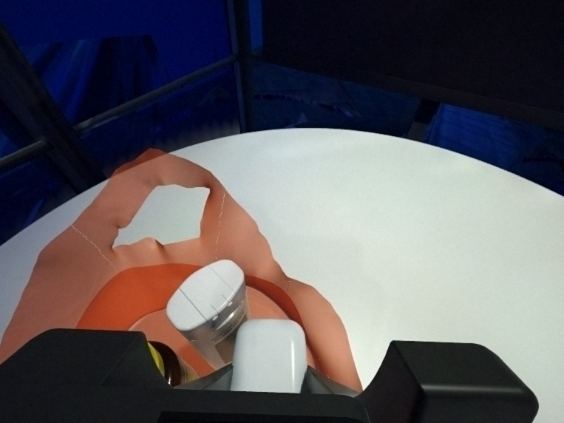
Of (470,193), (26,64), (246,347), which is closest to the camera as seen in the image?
(246,347)

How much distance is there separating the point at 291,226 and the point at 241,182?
0.114 m

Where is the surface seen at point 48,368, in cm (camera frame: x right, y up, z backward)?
(-3.7, -2.5, -3.9)

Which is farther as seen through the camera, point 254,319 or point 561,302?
point 561,302

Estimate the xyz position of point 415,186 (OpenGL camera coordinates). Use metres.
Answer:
(0.215, 0.040, -0.396)

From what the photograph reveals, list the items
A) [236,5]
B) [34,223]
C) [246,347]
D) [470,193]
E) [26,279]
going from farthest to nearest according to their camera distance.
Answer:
[236,5], [470,193], [34,223], [26,279], [246,347]

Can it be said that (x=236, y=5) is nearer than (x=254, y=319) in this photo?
No

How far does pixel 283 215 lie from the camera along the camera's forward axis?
34.1 centimetres

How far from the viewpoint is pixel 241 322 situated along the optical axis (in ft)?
0.573

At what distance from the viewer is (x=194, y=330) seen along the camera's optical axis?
5.13 inches

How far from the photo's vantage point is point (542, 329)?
254mm

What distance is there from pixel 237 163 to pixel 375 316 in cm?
30.0

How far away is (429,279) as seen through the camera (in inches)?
11.25

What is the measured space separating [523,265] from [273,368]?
35.4cm

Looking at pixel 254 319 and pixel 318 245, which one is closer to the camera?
pixel 254 319

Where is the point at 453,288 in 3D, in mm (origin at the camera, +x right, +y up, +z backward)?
(196, -87, -280)

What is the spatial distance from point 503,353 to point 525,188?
1.006ft

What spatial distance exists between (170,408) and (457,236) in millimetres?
390

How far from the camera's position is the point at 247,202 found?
1.162ft

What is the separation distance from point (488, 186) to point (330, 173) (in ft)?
0.859

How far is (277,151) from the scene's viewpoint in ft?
1.446

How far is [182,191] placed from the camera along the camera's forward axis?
1.186 ft

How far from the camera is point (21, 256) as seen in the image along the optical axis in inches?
10.99
